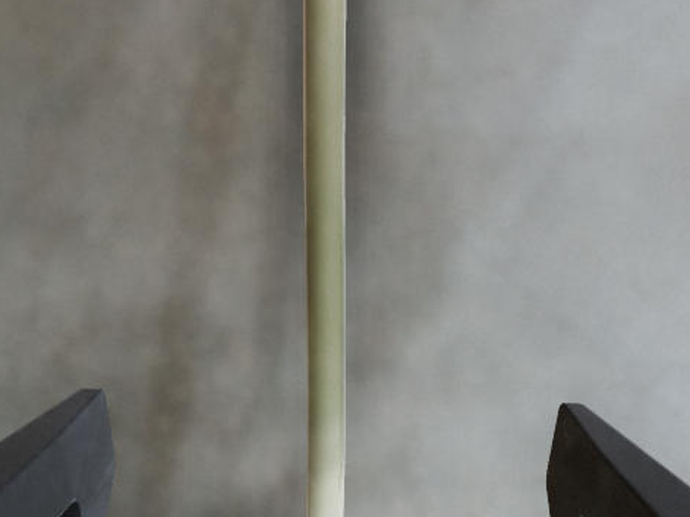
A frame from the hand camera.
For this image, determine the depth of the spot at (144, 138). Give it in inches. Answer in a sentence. The camera sees the spot at (144, 138) at a depth of 5.1 in.
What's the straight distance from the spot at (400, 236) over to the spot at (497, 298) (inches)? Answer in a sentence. Measured in 3D, the distance from the spot at (400, 236) to the spot at (497, 298) is 0.8 in.
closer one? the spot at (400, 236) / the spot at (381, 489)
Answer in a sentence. Comparing the spot at (400, 236) and the spot at (381, 489), the smaller distance from the camera belongs to the spot at (400, 236).
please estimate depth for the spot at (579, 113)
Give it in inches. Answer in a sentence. Seen from the camera, the spot at (579, 113) lies at a depth of 5.0 in.
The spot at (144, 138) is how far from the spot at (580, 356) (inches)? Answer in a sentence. The distance of the spot at (580, 356) from the spot at (144, 138) is about 3.1 in.
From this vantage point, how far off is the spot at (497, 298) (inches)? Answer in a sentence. The distance from the camera to the spot at (497, 298) comes out to 5.6 in.
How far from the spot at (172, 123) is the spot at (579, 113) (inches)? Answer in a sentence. Measured in 3D, the distance from the spot at (579, 113) to the spot at (172, 123) is 2.4 in.
